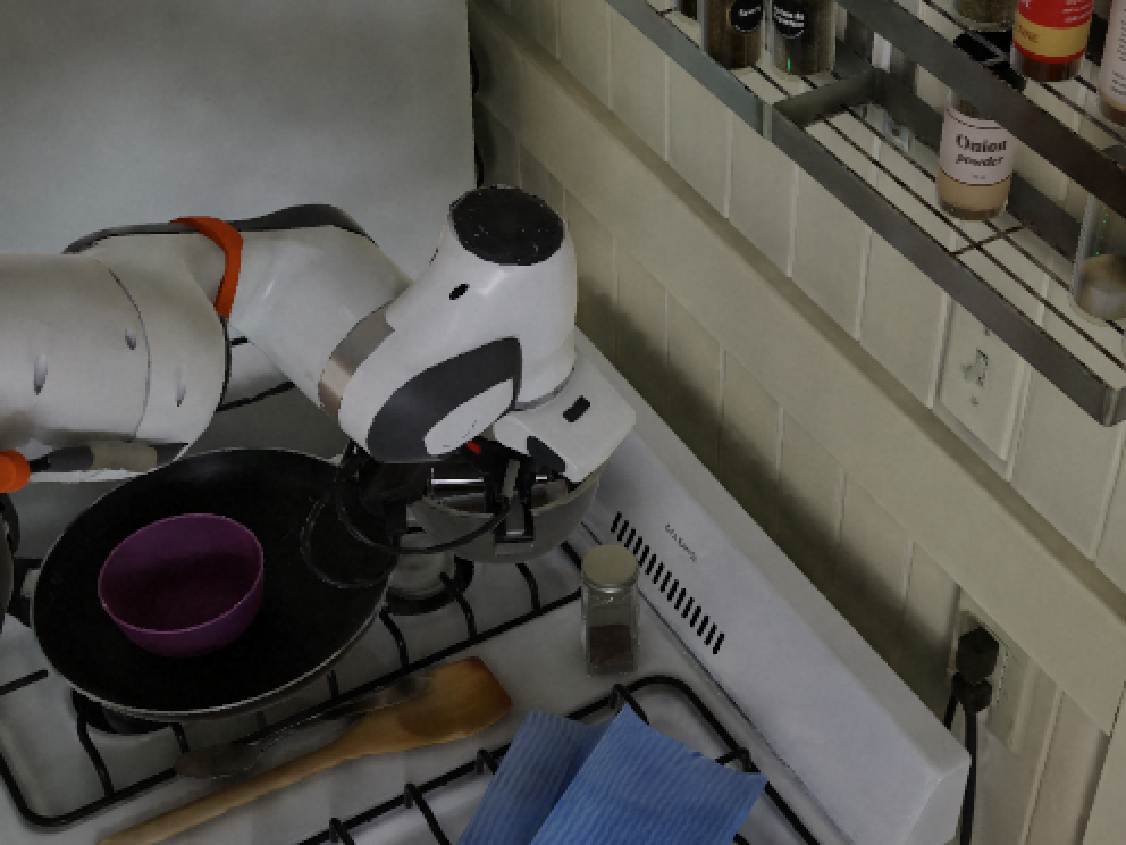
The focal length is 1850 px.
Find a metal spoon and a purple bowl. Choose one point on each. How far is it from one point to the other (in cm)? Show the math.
Metal spoon: at (207, 757), depth ≈ 134.9 cm
Purple bowl: at (209, 603), depth ≈ 141.7 cm
Gap in the image plane ≈ 11.0 cm
Depth gap = 141.7 − 134.9 = 6.8 cm
Total distance = √(gap in the image plane² + depth gap²) = √(11.0² + 6.8²) = 12.9 cm
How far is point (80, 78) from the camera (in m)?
1.330
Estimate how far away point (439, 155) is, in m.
1.563
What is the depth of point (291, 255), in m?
1.103
